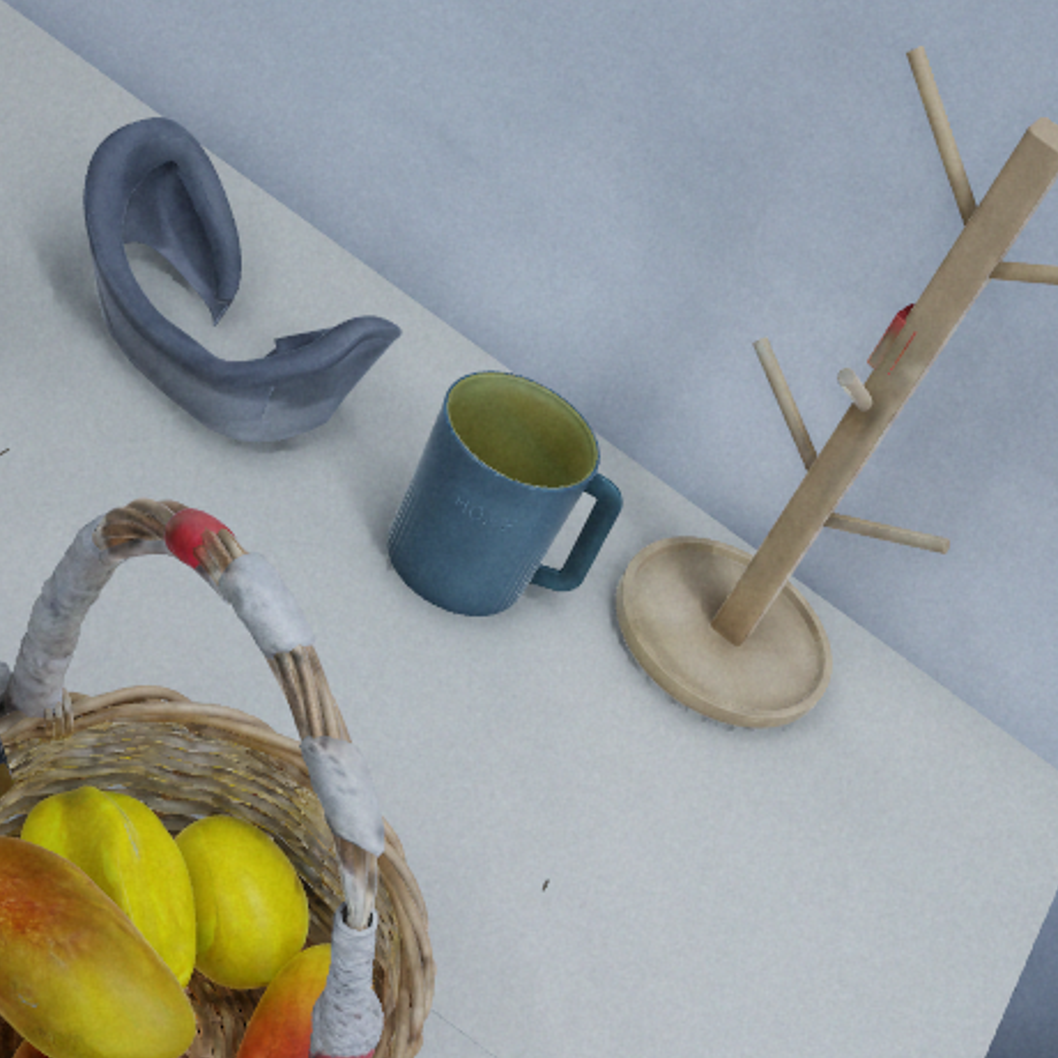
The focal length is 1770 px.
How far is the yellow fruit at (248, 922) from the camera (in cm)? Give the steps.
Actual size ~ 6.8 cm
Edge pixels: (233, 816), (258, 986)
Apparent size = sqrt((258 - 233)**2 + (986 - 816)**2) = 172 px
Distance = focal length * actual size / apparent size = 1770 * 6.8 / 172 = 70.0 cm
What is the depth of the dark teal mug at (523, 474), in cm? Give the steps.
Actual size ~ 12.0 cm
Edge pixels: (464, 616), (558, 393)
Apparent size = sqrt((558 - 464)**2 + (616 - 393)**2) = 242 px
Distance = focal length * actual size / apparent size = 1770 * 12.0 / 242 = 87.8 cm
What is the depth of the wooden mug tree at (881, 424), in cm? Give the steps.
Actual size ~ 33.8 cm
Edge pixels: (719, 721), (1048, 119)
Apparent size = sqrt((1048 - 719)**2 + (721 - 119)**2) = 686 px
Distance = focal length * actual size / apparent size = 1770 * 33.8 / 686 = 87.2 cm
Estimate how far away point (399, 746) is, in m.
0.829
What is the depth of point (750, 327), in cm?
95.1
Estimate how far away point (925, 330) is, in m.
0.798
